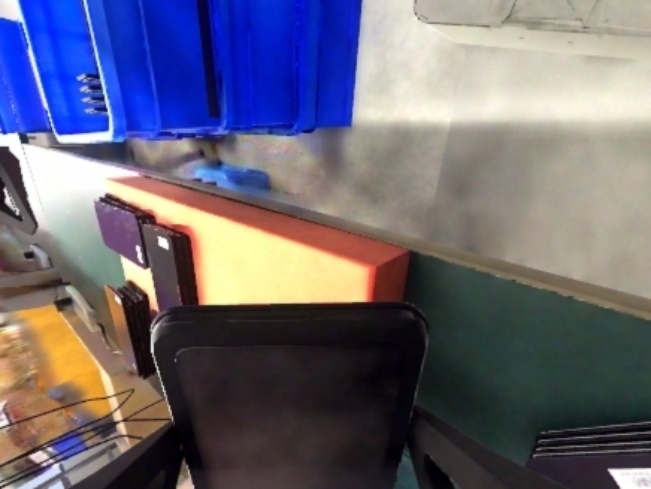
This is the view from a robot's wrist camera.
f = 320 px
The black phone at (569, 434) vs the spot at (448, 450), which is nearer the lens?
The spot at (448, 450).
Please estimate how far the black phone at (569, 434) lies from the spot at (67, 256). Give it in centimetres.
About 144.5 cm.
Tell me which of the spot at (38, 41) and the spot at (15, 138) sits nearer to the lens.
The spot at (38, 41).
